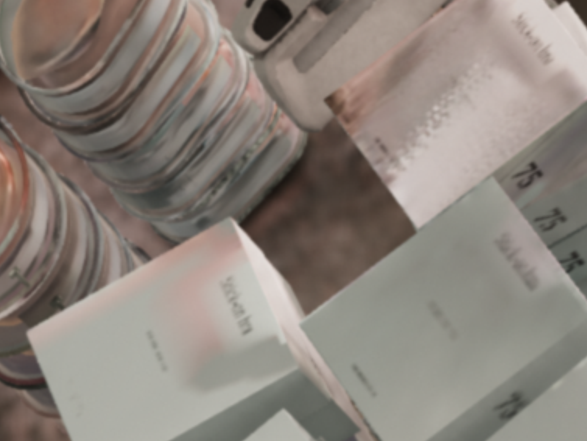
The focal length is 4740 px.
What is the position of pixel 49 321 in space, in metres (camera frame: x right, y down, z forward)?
(-0.174, 0.072, 3.388)

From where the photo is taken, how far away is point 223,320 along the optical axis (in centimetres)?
333.7

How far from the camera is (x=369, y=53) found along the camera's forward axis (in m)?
3.58

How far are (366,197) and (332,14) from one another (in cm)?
33.5

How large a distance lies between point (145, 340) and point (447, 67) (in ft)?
0.99

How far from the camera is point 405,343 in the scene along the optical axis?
3277 mm

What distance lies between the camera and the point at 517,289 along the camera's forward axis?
3263mm

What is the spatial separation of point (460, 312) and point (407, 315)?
39 mm

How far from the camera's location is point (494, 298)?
10.718 ft

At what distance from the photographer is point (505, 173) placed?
11.139 ft

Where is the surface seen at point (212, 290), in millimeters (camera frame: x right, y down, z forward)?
(-57, 49, 3350)

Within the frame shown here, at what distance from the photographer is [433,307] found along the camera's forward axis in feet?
10.76

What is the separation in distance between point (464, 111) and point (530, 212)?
94 mm

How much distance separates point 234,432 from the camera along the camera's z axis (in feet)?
10.95

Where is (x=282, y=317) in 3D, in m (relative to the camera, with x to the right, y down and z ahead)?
(-0.008, 0.068, 3.351)

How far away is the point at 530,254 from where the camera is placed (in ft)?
10.73
